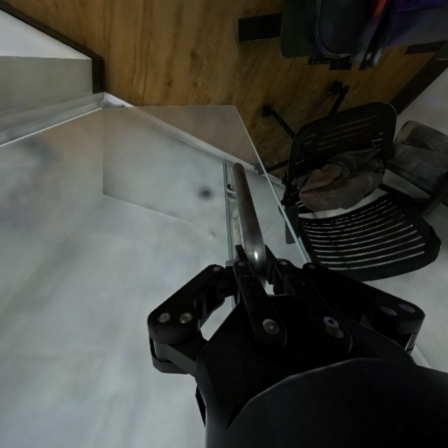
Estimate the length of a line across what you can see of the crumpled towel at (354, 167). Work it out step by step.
True size: about 12.0 cm
Endpoints: (353, 149), (355, 177)
Size in the image = sqrt((355 - 353)^2 + (177 - 149)^2) = 28 px
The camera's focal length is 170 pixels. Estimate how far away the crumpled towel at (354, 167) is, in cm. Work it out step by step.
Depth = focal length * true size / size in the image = 170 * 12.0 / 28 = 72.9 cm
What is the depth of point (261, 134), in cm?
111.4
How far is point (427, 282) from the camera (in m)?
0.66
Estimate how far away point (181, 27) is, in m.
0.79
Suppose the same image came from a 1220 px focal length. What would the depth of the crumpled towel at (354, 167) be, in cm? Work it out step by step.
Depth = focal length * true size / size in the image = 1220 * 12.0 / 28 = 522.9 cm
